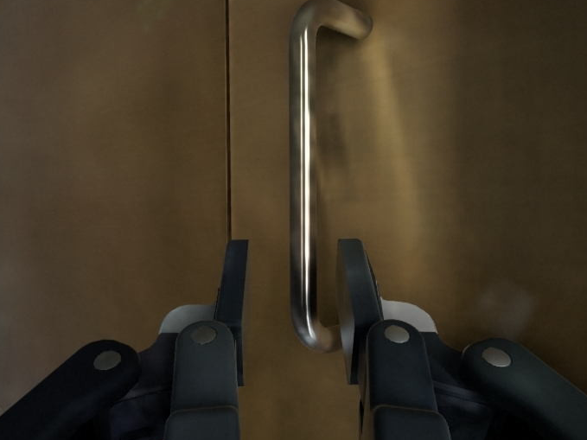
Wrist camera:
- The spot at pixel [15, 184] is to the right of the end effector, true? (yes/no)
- no
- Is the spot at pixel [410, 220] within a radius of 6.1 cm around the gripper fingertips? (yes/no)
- yes
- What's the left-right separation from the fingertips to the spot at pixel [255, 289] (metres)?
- 0.015 m left
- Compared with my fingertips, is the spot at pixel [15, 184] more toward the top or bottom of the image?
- top
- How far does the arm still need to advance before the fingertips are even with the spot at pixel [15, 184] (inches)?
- 12.3 in
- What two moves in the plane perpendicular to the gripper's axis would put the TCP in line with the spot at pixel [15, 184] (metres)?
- 0.269 m left; 0.119 m down
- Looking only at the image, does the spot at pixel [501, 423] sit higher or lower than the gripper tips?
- lower
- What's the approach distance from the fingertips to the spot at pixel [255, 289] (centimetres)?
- 4.4 cm
